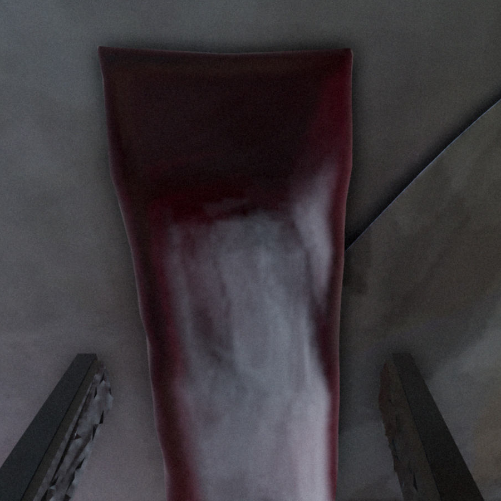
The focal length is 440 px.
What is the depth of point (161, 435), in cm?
10.7
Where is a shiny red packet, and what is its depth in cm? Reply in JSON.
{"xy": [245, 201], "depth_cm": 7.6}
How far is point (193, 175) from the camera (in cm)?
7.3
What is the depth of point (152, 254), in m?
0.081
